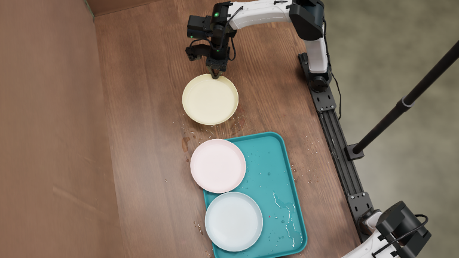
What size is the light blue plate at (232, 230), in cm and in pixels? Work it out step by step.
Actual size ≈ 18.4 cm
Edge pixels: (233, 191), (233, 251)
Size in the image = 251 - 191 = 60 px
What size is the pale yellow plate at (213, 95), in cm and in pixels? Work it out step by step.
Actual size ≈ 18.4 cm
Edge pixels: (182, 99), (238, 99)
Size in the image = 238 - 182 = 56 px
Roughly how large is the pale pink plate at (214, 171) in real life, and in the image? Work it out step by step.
Actual size ≈ 18.2 cm
Edge pixels: (190, 166), (245, 166)
Size in the image = 245 - 190 = 55 px
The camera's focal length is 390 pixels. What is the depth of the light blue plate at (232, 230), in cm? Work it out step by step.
Depth = focal length * actual size / size in the image = 390 * 18.4 / 60 = 119.6 cm
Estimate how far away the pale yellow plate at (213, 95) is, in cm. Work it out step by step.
Depth = focal length * actual size / size in the image = 390 * 18.4 / 56 = 128.1 cm
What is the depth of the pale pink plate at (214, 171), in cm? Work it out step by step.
Depth = focal length * actual size / size in the image = 390 * 18.2 / 55 = 129.1 cm
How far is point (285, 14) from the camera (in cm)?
100.7
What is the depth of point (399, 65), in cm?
229.5
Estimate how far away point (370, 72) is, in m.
2.28
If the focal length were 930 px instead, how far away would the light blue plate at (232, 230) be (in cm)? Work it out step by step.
Depth = focal length * actual size / size in the image = 930 * 18.4 / 60 = 285.2 cm
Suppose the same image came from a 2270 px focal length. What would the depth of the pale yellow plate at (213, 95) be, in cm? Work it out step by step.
Depth = focal length * actual size / size in the image = 2270 * 18.4 / 56 = 745.9 cm
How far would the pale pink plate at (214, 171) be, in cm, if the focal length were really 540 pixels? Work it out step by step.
Depth = focal length * actual size / size in the image = 540 * 18.2 / 55 = 178.7 cm
